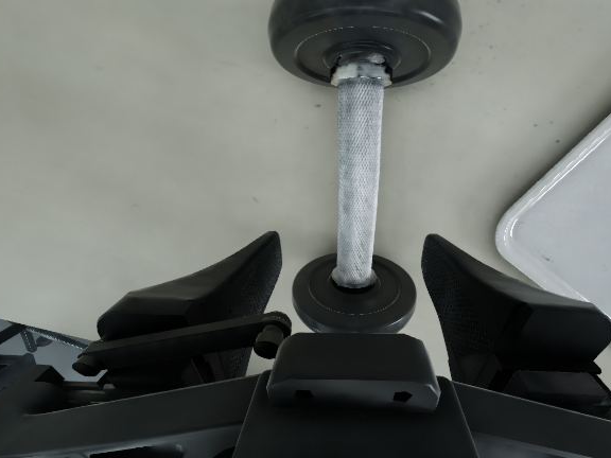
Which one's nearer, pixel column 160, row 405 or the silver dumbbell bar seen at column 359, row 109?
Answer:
It's pixel column 160, row 405.
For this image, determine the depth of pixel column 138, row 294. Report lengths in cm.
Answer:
Somewhere near 7.0 centimeters.
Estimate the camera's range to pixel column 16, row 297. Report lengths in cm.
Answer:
Roughly 32.9 centimeters.
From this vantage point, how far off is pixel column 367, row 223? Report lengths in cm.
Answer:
It's about 14.3 centimeters away.
